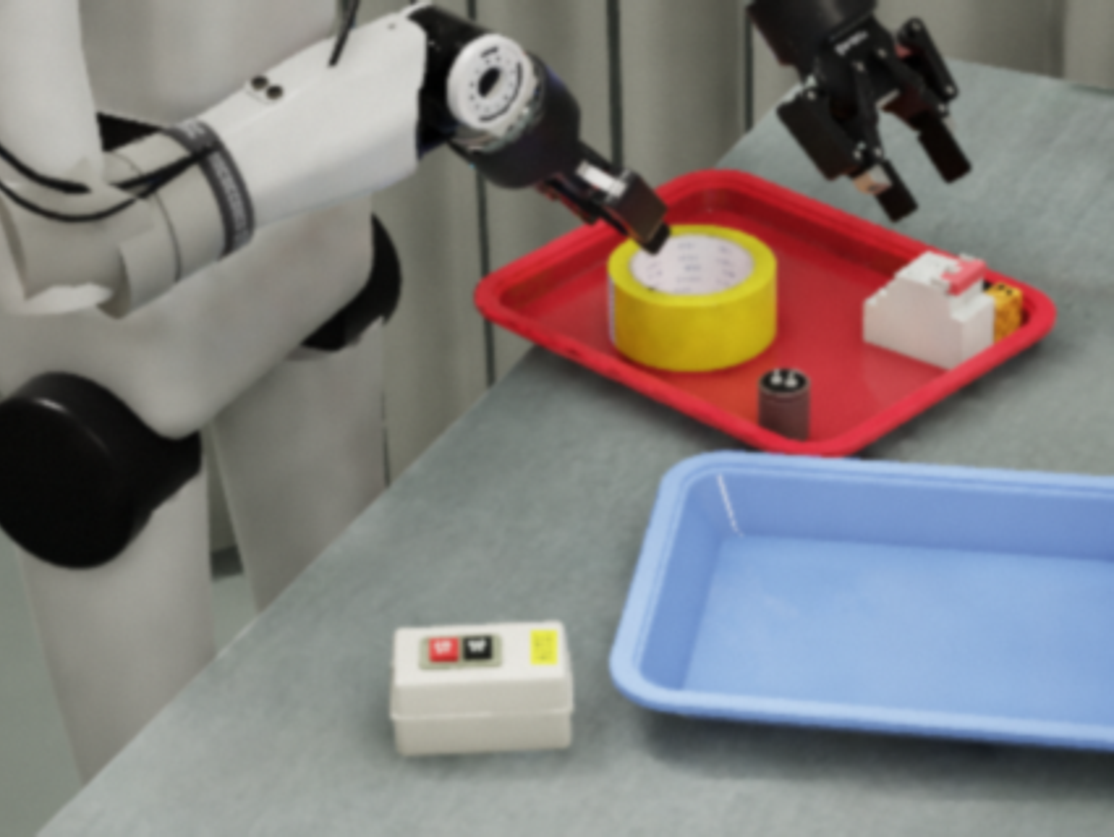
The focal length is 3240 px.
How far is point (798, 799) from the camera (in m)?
1.720
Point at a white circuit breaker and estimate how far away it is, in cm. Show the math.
Location: (924, 315)
Endpoints: (862, 309), (993, 309)
Apparent size = 993 - 862 = 131 px
Real size ≈ 8.5 cm
Distance = focal length · real size / apparent size = 3240 · 8.5 / 131 = 210.2 cm
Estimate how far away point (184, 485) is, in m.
2.080
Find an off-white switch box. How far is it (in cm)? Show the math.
Location: (482, 707)
Endpoints: (389, 693), (572, 684)
Apparent size = √((572 - 389)² + (693 - 684)²) = 183 px
Real size ≈ 9.9 cm
Distance = focal length · real size / apparent size = 3240 · 9.9 / 183 = 175.3 cm
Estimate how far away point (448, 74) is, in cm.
190.5
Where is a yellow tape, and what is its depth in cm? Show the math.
Location: (668, 323)
Endpoints: (609, 298), (776, 298)
Apparent size = 776 - 609 = 167 px
Real size ≈ 10.8 cm
Distance = focal length · real size / apparent size = 3240 · 10.8 / 167 = 209.5 cm
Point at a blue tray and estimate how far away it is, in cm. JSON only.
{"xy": [955, 581], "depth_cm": 187.8}
